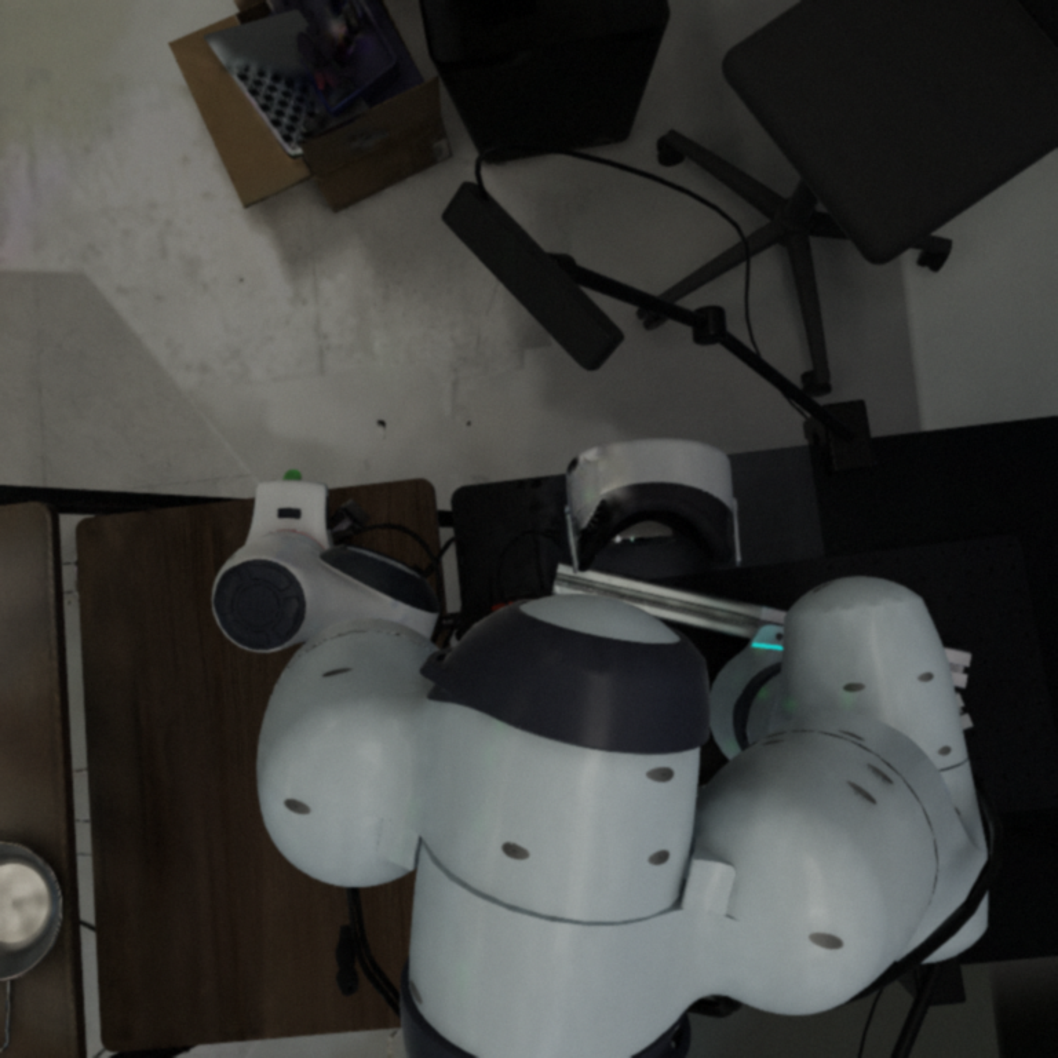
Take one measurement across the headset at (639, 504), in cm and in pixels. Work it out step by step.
Physical size ≈ 17.3 cm
Opposite edges: (565, 508), (735, 499)
Size in the image = sqrt((735 - 565)^2 + (508 - 499)^2) = 170 px
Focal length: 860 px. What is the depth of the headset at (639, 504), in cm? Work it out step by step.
Depth = focal length * physical size / size in the image = 860 * 17.3 / 170 = 87.5 cm
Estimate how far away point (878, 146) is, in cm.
128.6
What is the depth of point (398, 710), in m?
0.379
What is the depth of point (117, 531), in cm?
105.7
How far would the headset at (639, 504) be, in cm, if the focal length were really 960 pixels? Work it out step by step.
Depth = focal length * physical size / size in the image = 960 * 17.3 / 170 = 97.7 cm
